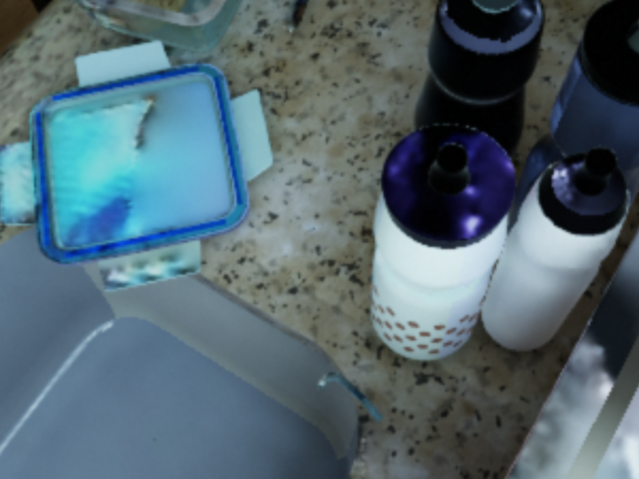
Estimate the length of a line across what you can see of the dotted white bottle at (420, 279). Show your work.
Real span ≈ 7.7 cm
Edge pixels: (372, 271), (487, 292)
Span in the image = sqrt((487 - 372)^2 + (292 - 271)^2) = 117 px
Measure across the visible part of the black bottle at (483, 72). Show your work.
Real span ≈ 6.6 cm
Edge pixels: (428, 61), (527, 82)
Span in the image = sqrt((527 - 428)^2 + (82 - 61)^2) = 101 px
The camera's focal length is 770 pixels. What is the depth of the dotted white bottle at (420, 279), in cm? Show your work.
Depth = focal length * real span / span in the image = 770 * 7.7 / 117 = 50.7 cm
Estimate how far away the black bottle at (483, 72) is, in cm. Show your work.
Depth = focal length * real span / span in the image = 770 * 6.6 / 101 = 50.3 cm
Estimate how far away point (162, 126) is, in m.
0.690
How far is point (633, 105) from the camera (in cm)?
42.3
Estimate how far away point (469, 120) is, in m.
0.529
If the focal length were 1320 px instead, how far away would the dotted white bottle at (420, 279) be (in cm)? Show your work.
Depth = focal length * real span / span in the image = 1320 * 7.7 / 117 = 86.9 cm
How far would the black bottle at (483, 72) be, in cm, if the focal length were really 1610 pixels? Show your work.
Depth = focal length * real span / span in the image = 1610 * 6.6 / 101 = 105.2 cm
